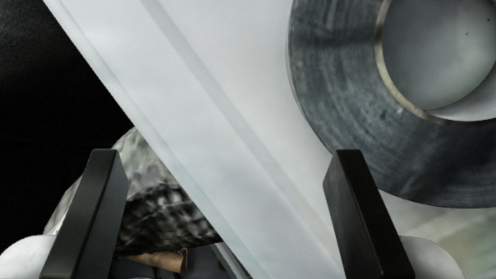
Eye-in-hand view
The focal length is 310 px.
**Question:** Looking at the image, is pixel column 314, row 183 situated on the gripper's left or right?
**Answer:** right

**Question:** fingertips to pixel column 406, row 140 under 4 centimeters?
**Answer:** no

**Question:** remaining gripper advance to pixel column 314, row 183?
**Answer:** roughly 5.0 centimeters

